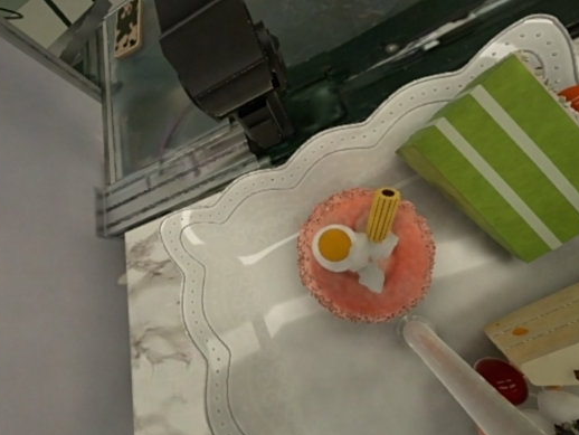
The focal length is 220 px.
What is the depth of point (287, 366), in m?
0.104
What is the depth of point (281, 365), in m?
0.104
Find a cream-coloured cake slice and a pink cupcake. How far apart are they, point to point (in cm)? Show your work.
Cream-coloured cake slice: pixel (578, 346), depth ≈ 5.5 cm
Pink cupcake: pixel (370, 243), depth ≈ 7.2 cm
Difference in the image plane ≈ 5.2 cm
Depth difference = 7.2 - 5.5 = 1.7 cm
Total distance = √(difference in the image plane² + depth difference²) = √(5.2² + 1.7²) = 5.5 cm
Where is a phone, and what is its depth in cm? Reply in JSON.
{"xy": [124, 48], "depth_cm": 43.1}
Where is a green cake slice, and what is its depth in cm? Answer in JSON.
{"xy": [550, 172], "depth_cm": 7.0}
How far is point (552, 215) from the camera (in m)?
0.074
